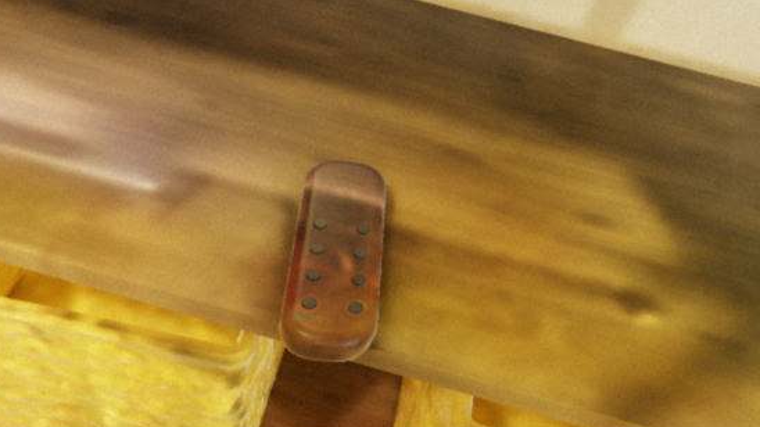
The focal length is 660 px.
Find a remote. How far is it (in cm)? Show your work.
Position in the image: (346, 204)
Edges: (291, 253), (381, 268)
Apparent span = √((381 - 291)² + (268 - 253)²) = 91 px
True span ≈ 4.3 cm
Distance from the camera = focal length × true span / apparent span = 660 × 4.3 / 91 = 31.2 cm
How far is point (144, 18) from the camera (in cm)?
44.9
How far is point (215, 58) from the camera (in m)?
0.431
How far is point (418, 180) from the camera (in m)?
0.385
